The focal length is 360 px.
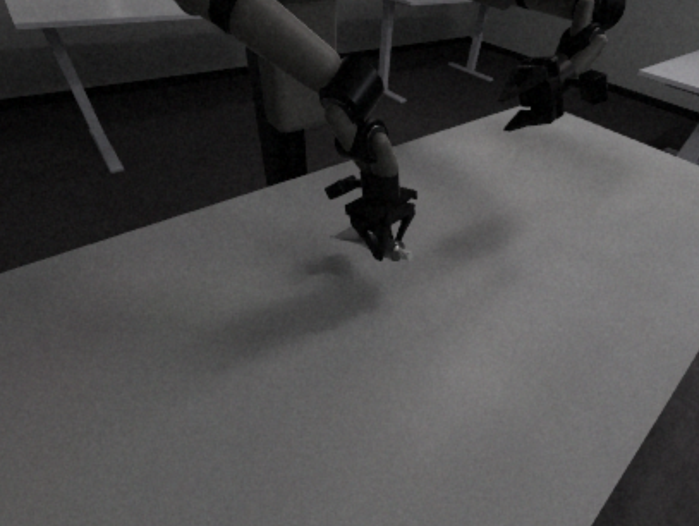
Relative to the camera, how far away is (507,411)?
0.487 meters

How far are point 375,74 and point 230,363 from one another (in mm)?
431

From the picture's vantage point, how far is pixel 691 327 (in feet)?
1.918

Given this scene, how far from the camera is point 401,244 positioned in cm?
57.2

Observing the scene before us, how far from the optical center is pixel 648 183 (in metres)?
0.918

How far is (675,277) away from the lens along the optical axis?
0.668 m

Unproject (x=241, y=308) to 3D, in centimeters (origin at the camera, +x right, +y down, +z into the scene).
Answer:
(-17.1, 7.3, 60.6)

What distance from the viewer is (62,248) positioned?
6.198 ft

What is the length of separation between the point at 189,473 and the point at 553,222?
0.804m

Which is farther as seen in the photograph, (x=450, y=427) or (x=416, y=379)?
(x=416, y=379)

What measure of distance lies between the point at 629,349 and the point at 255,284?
2.067ft

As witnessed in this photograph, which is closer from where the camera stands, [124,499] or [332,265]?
[124,499]

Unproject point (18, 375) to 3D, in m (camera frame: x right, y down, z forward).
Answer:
(-0.434, 0.148, 0.527)

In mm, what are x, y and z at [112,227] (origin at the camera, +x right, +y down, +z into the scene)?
(-1226, -186, 2004)

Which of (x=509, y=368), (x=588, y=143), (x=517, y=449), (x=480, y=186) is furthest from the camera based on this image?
(x=588, y=143)

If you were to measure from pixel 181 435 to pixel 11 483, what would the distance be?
6.59 inches

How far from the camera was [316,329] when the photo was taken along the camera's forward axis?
579 mm

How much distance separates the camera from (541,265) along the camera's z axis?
68.6 centimetres

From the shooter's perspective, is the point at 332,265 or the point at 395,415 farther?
the point at 332,265

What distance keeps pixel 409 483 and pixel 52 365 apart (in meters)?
0.499

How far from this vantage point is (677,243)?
0.742 metres

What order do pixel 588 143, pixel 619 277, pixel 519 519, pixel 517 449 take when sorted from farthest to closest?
1. pixel 588 143
2. pixel 619 277
3. pixel 517 449
4. pixel 519 519

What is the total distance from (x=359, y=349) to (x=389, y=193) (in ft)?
0.781
